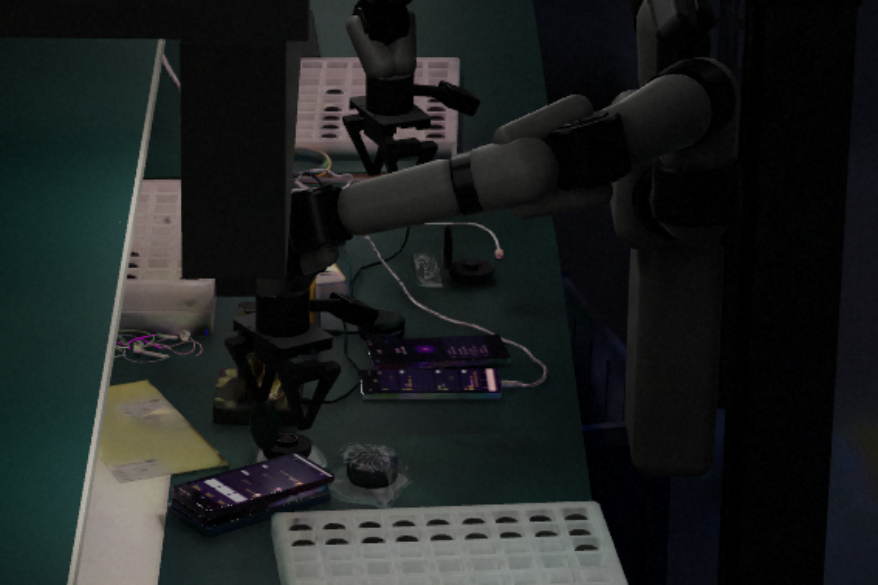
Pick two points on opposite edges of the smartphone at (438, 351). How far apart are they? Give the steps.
Actual size ≈ 16.3 cm
Endpoints: (367, 355), (506, 349)
Apparent size = √((506 − 367)² + (355 − 349)²) = 139 px
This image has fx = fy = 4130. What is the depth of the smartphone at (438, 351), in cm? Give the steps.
Distance = focal length × actual size ÷ apparent size = 4130 × 16.3 ÷ 139 = 484.3 cm
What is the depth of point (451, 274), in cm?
497.0
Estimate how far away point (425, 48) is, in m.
5.787
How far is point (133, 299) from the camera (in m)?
4.799
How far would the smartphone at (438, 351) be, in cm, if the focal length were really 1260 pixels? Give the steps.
Distance = focal length × actual size ÷ apparent size = 1260 × 16.3 ÷ 139 = 147.8 cm
